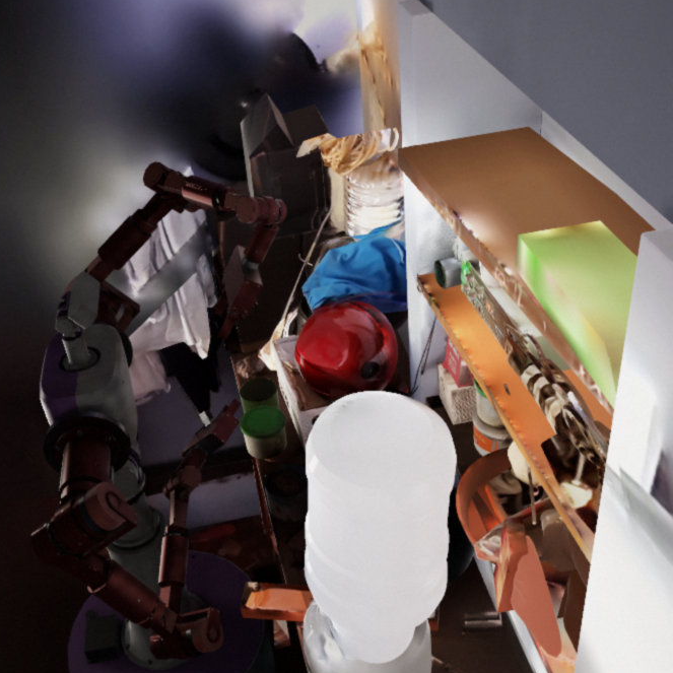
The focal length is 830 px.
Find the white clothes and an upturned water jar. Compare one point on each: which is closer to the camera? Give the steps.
White clothes: at (184, 318), depth: about 242.4 cm
Upturned water jar: at (361, 489), depth: about 117.7 cm
Depths: 117.7 < 242.4
Answer: upturned water jar
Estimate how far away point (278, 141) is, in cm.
220.7
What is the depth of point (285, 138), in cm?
220.5
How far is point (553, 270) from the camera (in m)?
1.085
